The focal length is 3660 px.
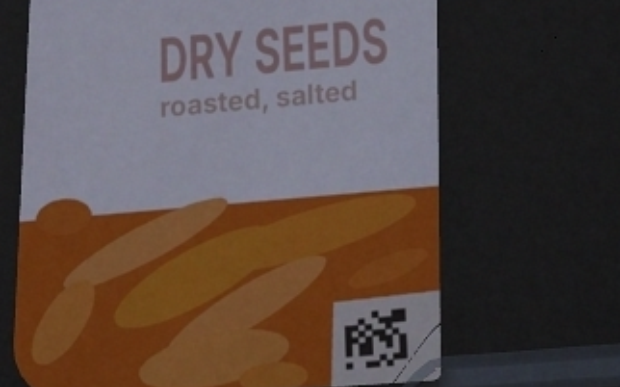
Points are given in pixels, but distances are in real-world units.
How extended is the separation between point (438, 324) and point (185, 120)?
42mm

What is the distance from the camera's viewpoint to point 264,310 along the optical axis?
0.43 m

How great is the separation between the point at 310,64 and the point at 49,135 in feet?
0.11

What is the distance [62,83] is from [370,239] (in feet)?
0.15

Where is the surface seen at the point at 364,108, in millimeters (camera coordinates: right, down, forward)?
(7, -10, 443)

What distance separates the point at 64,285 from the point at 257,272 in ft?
0.08

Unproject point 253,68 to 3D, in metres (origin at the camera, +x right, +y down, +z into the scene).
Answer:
(-0.007, -0.015, 0.448)

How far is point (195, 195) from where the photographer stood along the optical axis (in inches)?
17.35

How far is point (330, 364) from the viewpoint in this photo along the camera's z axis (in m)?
0.43

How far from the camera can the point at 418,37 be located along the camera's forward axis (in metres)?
0.45

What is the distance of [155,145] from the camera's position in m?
0.45

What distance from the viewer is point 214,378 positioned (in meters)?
0.43

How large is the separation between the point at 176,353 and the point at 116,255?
15 mm

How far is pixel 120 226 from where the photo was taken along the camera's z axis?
17.33 inches

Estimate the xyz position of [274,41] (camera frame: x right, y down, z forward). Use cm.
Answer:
(-0.4, -1.9, 44.9)

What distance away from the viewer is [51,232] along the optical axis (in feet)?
1.45

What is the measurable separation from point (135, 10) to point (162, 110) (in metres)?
0.01

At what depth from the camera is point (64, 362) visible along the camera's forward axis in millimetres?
433
